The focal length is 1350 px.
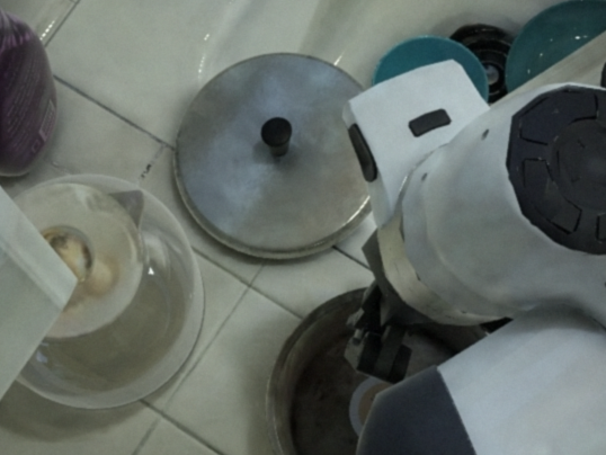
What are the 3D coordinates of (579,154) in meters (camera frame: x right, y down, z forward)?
(0.106, -0.028, 0.521)

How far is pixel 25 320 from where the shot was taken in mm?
439

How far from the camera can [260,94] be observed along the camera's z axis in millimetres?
988

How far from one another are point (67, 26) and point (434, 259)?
20.44 inches

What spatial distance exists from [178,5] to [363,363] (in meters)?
0.404

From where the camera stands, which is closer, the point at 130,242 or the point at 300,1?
the point at 130,242

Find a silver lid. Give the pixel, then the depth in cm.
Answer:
(234, 134), 98.0 cm

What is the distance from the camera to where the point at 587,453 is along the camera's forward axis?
53.0 cm

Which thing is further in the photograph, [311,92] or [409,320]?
[311,92]

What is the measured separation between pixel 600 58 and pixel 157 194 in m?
0.392

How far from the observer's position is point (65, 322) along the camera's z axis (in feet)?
2.703

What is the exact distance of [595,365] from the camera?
54.1 cm

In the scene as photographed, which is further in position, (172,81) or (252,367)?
(172,81)

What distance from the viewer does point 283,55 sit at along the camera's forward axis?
0.998 meters

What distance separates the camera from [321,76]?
3.251 feet

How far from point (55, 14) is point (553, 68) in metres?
0.410

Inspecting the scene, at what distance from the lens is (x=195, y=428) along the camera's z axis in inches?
37.20

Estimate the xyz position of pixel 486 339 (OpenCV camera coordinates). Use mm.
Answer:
(78, 48, 576)
